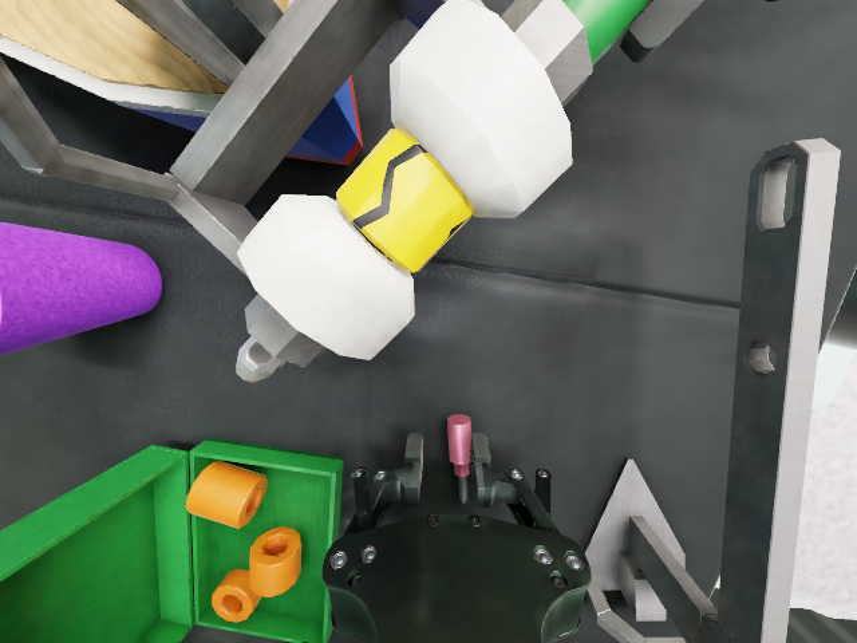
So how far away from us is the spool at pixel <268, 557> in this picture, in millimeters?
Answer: approx. 203 mm
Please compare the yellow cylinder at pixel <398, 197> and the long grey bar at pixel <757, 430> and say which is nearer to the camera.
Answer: the yellow cylinder
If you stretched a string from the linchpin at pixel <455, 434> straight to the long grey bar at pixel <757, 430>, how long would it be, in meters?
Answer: approx. 0.129 m
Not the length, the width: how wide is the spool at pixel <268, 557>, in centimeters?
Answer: approx. 3.0 cm
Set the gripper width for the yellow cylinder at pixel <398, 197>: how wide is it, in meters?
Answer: approx. 0.029 m
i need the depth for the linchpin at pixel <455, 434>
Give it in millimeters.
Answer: approx. 193 mm
